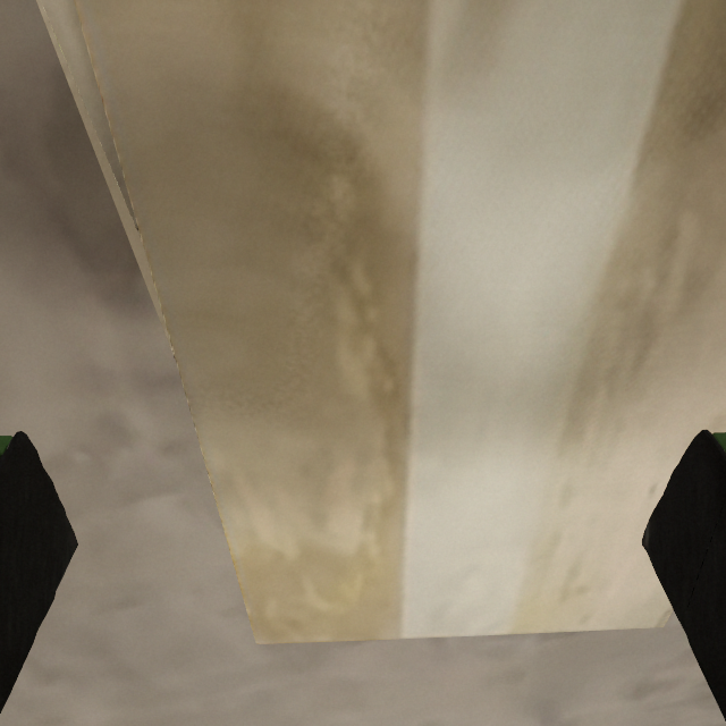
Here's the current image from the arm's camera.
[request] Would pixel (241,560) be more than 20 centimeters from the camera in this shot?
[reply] yes
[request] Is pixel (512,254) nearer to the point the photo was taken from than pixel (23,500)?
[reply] no
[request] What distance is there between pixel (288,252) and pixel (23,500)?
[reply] about 12.7 centimeters
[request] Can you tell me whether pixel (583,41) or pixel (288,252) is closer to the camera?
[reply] pixel (583,41)
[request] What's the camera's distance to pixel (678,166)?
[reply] about 17.4 centimeters
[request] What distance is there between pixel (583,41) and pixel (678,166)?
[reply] about 5.0 centimeters
